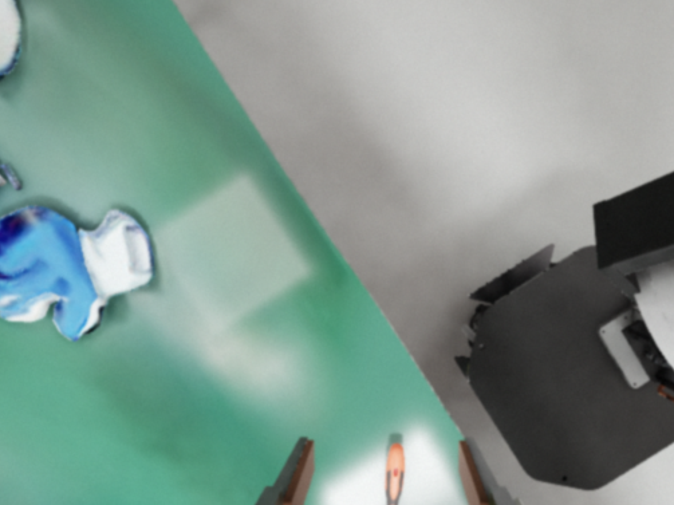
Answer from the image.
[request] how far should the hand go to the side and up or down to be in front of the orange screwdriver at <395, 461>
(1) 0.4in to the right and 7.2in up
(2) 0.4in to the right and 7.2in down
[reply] (2)
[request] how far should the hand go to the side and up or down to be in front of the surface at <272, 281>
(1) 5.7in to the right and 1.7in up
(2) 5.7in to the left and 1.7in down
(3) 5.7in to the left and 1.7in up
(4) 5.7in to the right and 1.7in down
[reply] (3)
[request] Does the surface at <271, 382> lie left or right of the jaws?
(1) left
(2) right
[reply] (1)
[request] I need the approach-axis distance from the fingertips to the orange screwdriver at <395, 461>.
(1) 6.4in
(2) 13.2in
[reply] (2)
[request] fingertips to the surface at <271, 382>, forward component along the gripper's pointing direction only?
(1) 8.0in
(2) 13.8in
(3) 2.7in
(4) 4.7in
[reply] (2)
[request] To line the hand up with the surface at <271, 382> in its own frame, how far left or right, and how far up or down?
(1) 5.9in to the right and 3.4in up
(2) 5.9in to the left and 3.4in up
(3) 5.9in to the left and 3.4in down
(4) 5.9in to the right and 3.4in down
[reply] (3)
